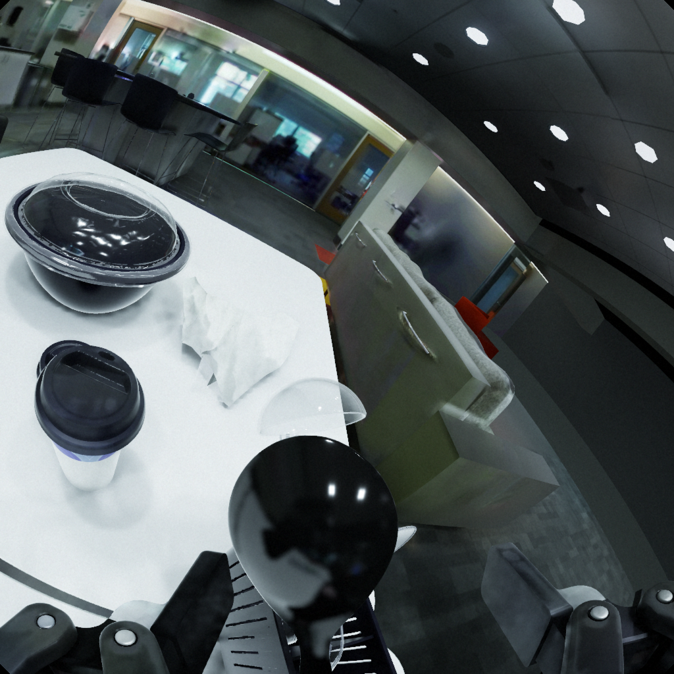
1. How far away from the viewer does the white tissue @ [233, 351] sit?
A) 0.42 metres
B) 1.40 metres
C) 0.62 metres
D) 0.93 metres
A) 0.42 metres
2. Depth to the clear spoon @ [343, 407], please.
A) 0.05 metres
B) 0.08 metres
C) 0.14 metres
C) 0.14 metres
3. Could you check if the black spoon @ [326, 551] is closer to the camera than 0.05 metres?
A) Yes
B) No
B) No
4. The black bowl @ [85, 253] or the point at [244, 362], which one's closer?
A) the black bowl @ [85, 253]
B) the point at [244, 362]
A) the black bowl @ [85, 253]
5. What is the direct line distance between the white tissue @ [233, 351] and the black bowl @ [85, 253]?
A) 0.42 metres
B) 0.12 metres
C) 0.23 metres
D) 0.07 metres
C) 0.23 metres
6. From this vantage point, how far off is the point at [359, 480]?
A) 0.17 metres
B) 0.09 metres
B) 0.09 metres
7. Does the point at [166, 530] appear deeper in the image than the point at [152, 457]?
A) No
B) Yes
A) No
